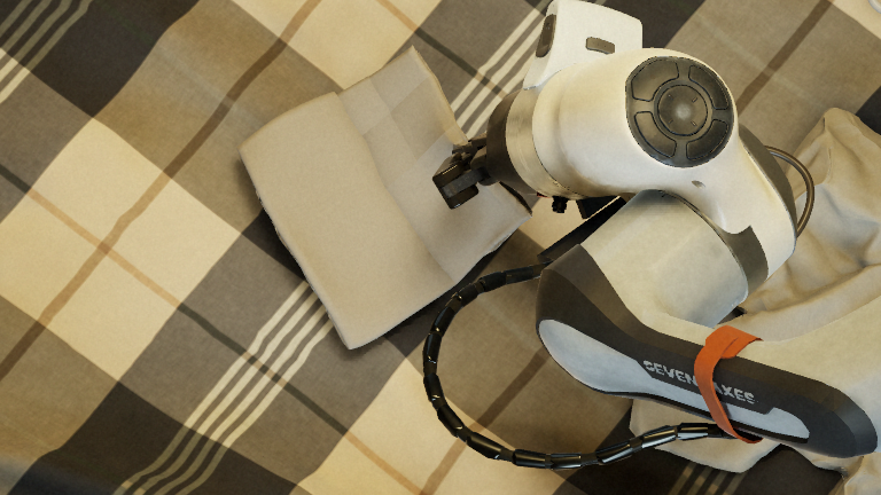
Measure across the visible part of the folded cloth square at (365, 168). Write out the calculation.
Actual size ≈ 17.8 cm
Edges: (318, 97), (447, 290)
Size in the image = √((447 − 318)² + (290 − 97)²) = 232 px
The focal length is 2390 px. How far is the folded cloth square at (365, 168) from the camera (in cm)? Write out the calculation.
Distance from the camera = focal length × actual size / size in the image = 2390 × 17.8 / 232 = 183.4 cm
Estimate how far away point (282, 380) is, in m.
1.82
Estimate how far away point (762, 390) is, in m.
1.36
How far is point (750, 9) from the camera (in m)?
1.94
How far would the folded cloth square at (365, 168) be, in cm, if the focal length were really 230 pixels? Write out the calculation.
Distance from the camera = focal length × actual size / size in the image = 230 × 17.8 / 232 = 17.6 cm
